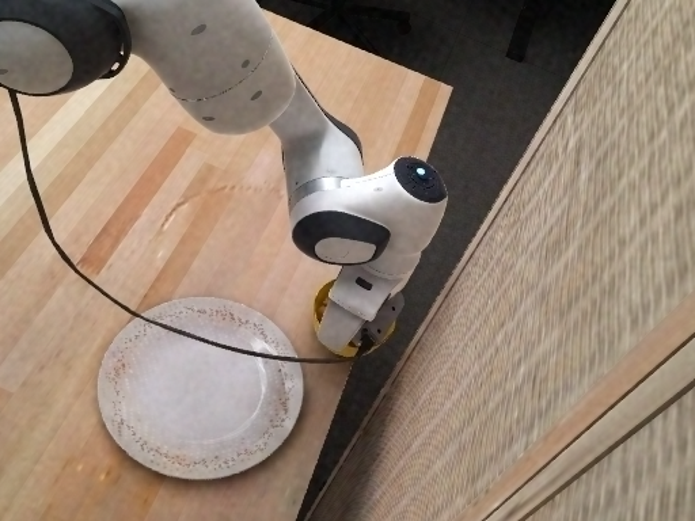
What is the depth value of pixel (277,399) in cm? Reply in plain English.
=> 98.3 cm from the camera.
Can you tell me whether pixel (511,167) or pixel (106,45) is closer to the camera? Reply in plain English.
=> Pixel (106,45) sits closer.
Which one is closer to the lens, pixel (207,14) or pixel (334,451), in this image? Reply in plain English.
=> Pretty sure it's pixel (207,14).
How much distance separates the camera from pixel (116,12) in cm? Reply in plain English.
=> Pixel (116,12) sits about 55.7 cm away.
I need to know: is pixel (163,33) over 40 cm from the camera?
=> Yep.
